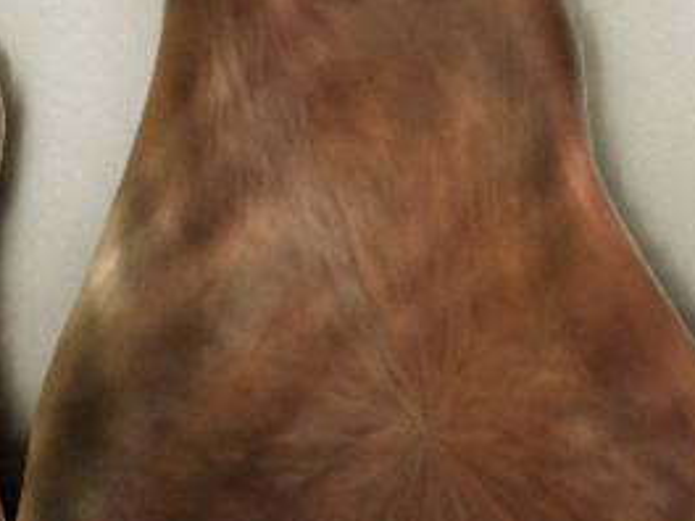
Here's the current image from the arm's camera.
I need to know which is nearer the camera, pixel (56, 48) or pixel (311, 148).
pixel (311, 148)

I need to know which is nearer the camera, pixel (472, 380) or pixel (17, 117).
pixel (472, 380)

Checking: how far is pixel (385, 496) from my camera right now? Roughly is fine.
0.14 metres

